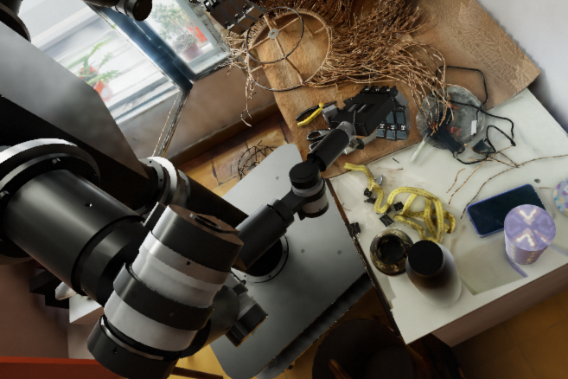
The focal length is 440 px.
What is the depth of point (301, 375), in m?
1.636
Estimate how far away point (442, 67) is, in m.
1.233
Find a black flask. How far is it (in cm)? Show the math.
Pixel: (431, 257)
Endpoints: (416, 287), (452, 257)
Size in the image = √((452 - 416)² + (287 - 257)²) = 47 px
Real size ≈ 8.4 cm
Distance from the camera = focal length × real size / size in the image = 440 × 8.4 / 47 = 78.6 cm
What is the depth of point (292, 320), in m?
1.331
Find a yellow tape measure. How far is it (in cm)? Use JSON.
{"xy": [438, 234], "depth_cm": 102.3}
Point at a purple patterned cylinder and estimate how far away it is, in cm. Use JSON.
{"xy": [535, 229], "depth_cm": 81.3}
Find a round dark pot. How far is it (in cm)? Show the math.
Pixel: (392, 255)
Endpoints: (385, 274), (395, 229)
Size in the image = √((395 - 385)² + (274 - 229)²) = 46 px
Real size ≈ 9.8 cm
Distance from the camera = focal length × real size / size in the image = 440 × 9.8 / 46 = 93.7 cm
